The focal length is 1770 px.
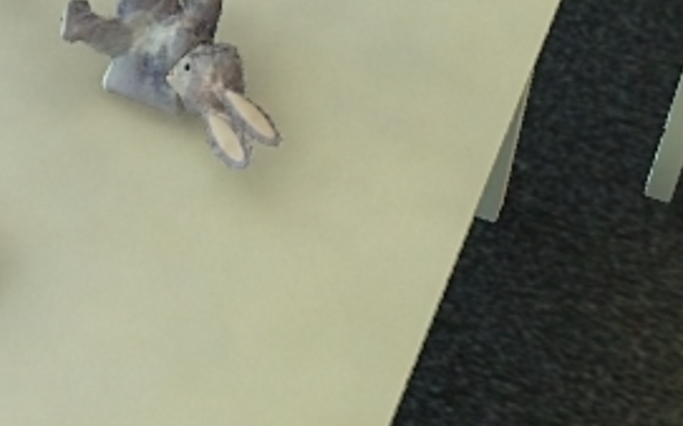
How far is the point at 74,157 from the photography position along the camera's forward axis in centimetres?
235.1

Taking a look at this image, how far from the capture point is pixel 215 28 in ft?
7.882

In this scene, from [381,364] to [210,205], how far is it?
12.64 inches

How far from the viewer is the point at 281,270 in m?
2.266

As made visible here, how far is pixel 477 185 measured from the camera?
93.23 inches

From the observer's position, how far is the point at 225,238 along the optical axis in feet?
7.514

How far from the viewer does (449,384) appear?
305.9 cm

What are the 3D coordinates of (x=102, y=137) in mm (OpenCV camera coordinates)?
(-323, -102, 2374)

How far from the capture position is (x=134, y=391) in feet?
7.047

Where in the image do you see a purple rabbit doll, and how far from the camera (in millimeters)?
(154,44), 2364 millimeters

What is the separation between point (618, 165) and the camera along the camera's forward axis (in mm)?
3367

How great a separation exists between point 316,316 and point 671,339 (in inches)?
43.48

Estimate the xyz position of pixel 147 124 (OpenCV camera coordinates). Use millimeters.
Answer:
(-263, -120, 2392)

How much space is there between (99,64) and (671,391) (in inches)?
47.86
